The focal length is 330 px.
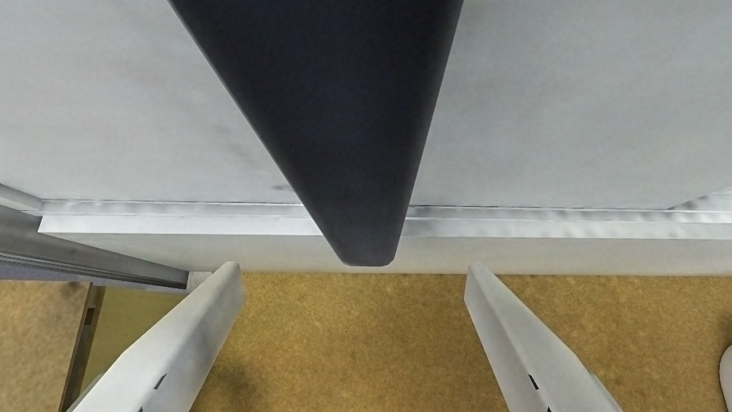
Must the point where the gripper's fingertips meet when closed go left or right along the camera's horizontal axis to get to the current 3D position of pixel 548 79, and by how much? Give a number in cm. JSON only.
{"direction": "right", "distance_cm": 7.2}

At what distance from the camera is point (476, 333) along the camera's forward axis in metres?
0.454

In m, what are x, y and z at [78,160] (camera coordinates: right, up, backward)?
(-0.169, 0.027, -0.192)

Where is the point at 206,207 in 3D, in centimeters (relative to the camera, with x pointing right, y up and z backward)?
(-12.7, -0.1, -26.0)

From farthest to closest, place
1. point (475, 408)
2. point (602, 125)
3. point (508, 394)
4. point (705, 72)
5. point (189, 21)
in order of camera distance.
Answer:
point (475, 408) > point (602, 125) > point (705, 72) > point (508, 394) > point (189, 21)

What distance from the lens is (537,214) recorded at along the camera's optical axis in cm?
26.0

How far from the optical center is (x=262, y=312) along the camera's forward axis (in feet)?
1.523

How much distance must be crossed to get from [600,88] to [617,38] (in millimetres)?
26

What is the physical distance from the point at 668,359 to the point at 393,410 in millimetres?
380

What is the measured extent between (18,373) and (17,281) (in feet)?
0.242

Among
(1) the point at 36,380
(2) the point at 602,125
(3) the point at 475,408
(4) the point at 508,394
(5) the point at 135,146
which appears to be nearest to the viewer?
(4) the point at 508,394

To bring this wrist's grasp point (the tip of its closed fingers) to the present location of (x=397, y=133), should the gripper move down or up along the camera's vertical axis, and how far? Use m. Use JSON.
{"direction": "up", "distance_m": 0.036}

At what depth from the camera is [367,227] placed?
0.267 ft

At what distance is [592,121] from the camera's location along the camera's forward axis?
147mm

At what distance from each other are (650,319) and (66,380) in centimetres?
66.4

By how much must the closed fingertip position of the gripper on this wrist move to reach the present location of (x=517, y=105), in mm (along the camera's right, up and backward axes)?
(68, 69, -19)

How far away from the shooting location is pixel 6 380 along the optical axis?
249 millimetres

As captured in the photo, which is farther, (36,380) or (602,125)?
(36,380)

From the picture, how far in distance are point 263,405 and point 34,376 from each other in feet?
0.824

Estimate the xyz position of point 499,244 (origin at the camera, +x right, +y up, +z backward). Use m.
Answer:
(0.117, -0.033, -0.285)

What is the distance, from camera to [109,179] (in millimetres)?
218

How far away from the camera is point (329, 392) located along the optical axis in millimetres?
432

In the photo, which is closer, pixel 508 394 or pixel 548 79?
pixel 508 394

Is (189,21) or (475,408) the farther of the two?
(475,408)

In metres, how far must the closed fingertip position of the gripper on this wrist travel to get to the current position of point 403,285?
0.373

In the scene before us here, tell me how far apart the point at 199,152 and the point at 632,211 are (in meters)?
0.318

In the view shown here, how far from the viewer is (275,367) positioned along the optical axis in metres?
0.442
